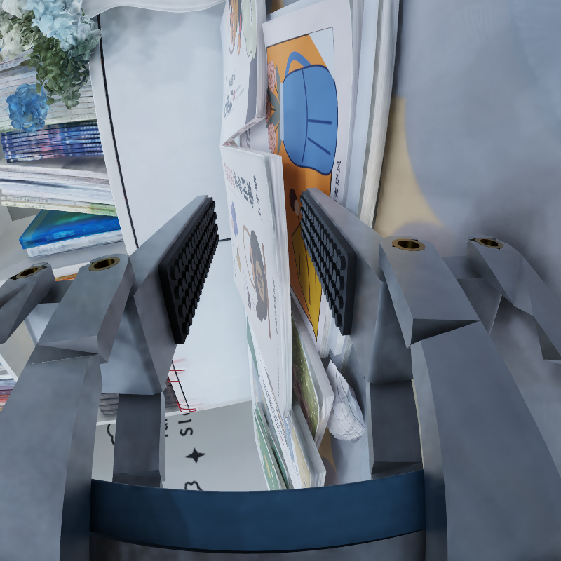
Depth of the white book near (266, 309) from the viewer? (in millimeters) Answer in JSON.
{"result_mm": 210}
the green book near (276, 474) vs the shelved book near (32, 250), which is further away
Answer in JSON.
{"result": "shelved book"}
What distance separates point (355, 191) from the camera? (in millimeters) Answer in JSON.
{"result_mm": 107}
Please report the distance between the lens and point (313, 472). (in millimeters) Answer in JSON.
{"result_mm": 168}
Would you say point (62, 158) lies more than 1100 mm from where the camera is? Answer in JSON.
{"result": false}
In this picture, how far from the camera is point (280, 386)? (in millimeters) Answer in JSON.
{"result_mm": 197}
